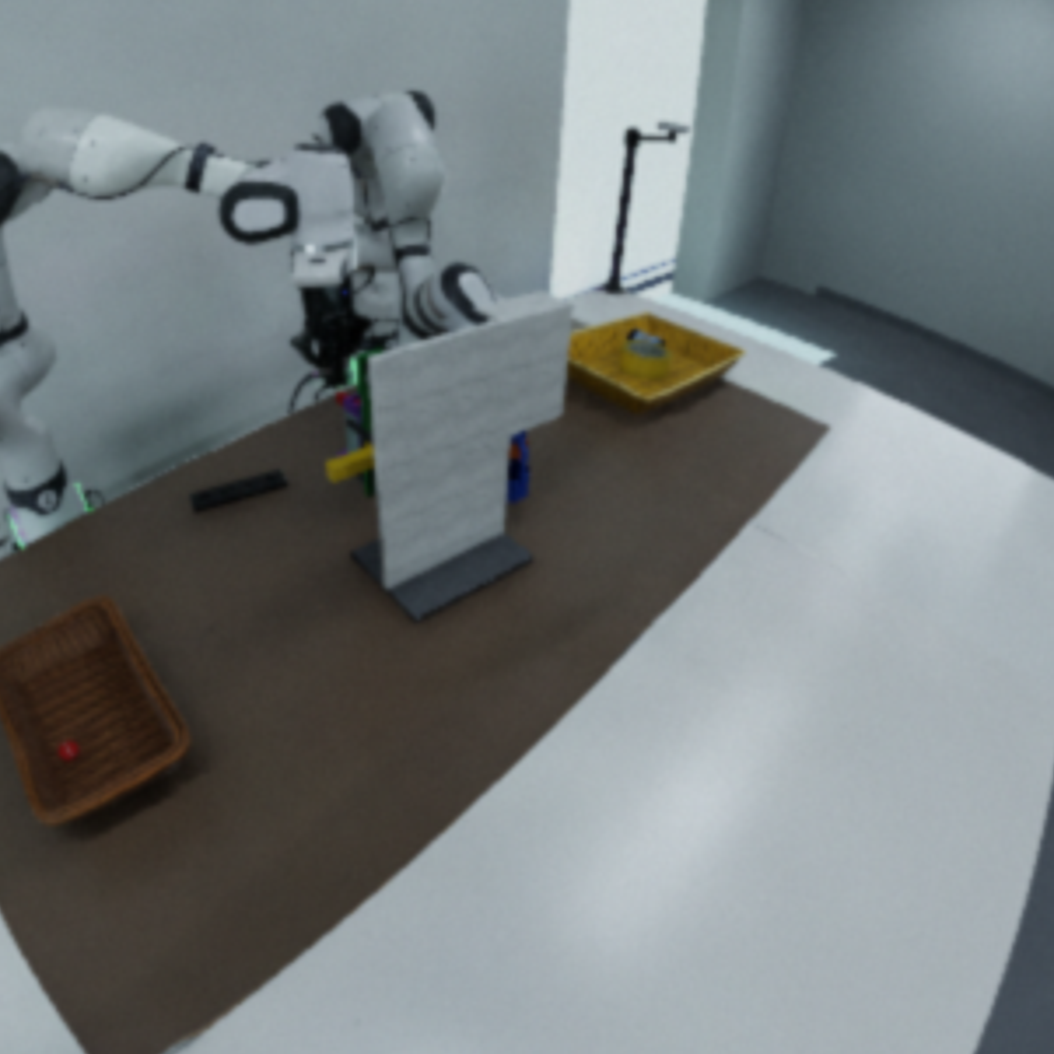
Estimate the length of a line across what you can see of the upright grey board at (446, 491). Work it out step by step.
Real size ≈ 36.0 cm
Opposite edges: (433, 615), (464, 329)
Size in pixels = √((464 − 433)² + (615 − 329)²) = 288 px
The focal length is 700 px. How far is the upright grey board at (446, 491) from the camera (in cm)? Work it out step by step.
Depth = focal length × real size / size in pixels = 700 × 36.0 / 288 = 87.5 cm
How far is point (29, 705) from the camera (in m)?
0.723
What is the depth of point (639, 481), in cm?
115.1
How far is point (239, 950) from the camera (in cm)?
54.2
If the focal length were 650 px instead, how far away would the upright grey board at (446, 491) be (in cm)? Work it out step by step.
Depth = focal length × real size / size in pixels = 650 × 36.0 / 288 = 81.2 cm
